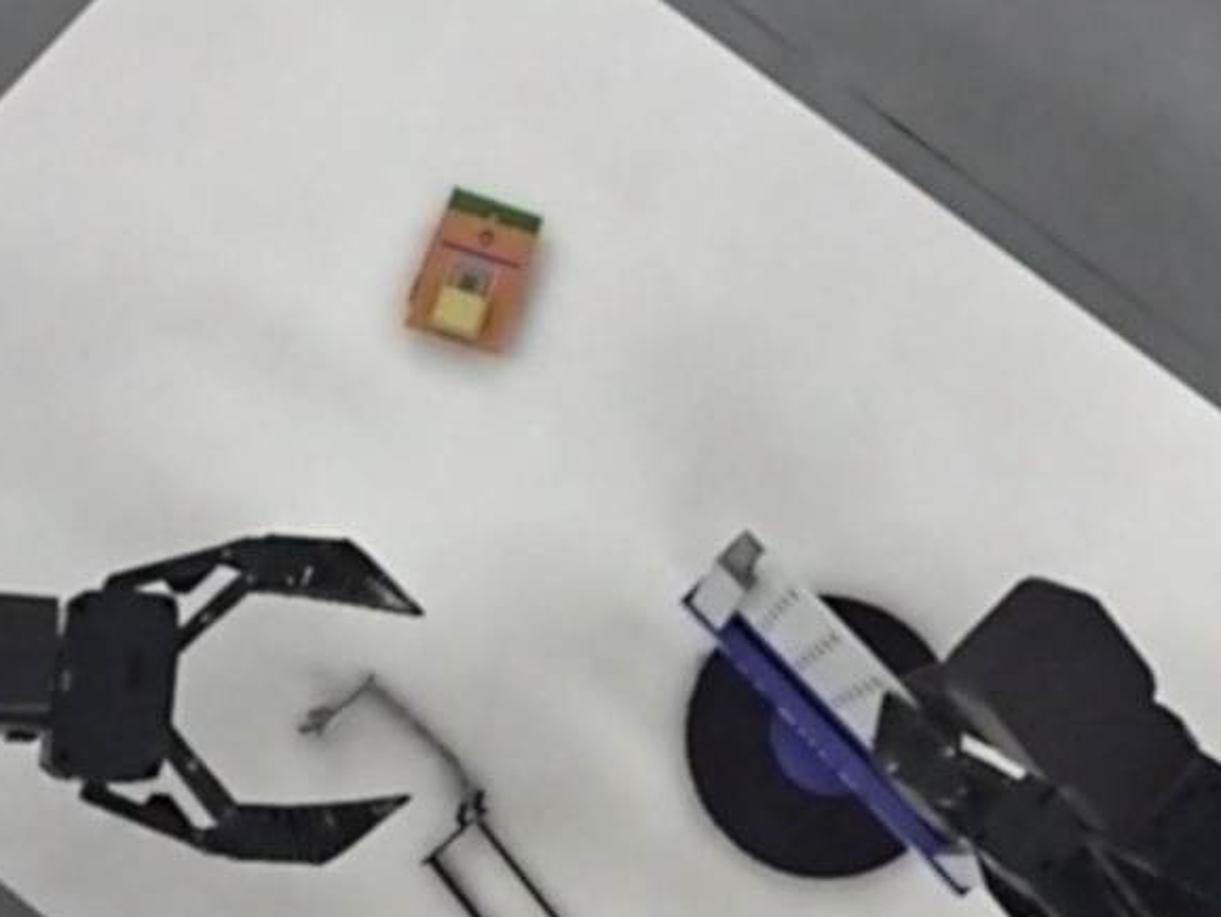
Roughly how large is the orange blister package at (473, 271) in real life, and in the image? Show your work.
Physical size ≈ 7.2 cm
Edge pixels: (449, 342), (491, 222)
Apparent size = √((491 − 449)² + (342 − 222)²) = 127 px
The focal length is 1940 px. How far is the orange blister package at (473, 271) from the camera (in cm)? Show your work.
Depth = focal length × physical size ÷ apparent size = 1940 × 7.2 ÷ 127 = 110.0 cm
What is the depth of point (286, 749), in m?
1.016
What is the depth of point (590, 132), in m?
1.116
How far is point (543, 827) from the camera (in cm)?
101.8
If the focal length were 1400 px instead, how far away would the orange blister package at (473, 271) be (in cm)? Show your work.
Depth = focal length × physical size ÷ apparent size = 1400 × 7.2 ÷ 127 = 79.4 cm
